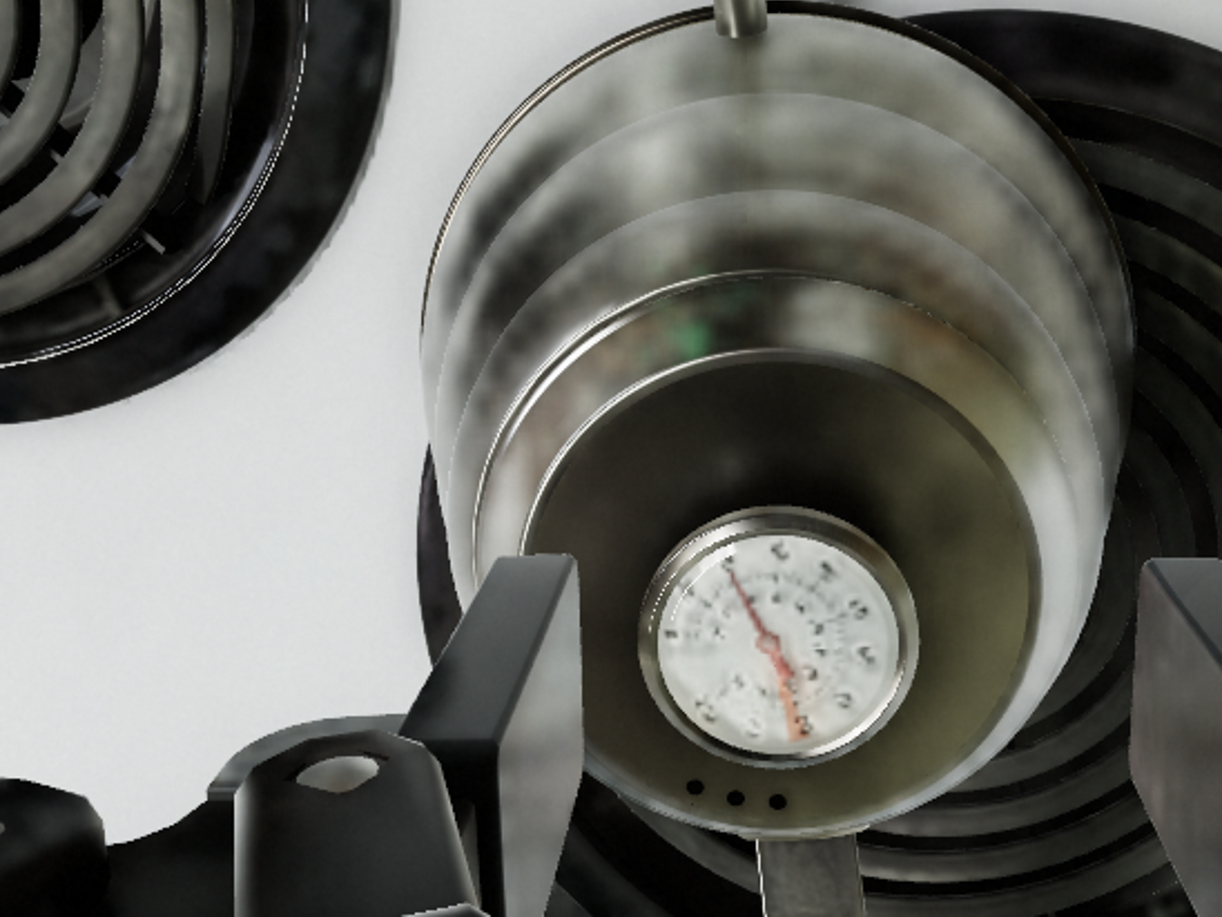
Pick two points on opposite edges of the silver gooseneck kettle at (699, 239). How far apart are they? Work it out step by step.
Physical span ≈ 12.5 cm
Edges: (448, 208), (1132, 294)
Apparent span = √((1132 - 448)² + (294 - 208)²) = 689 px
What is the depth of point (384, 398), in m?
0.311
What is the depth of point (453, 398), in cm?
22.7
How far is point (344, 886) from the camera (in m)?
0.072
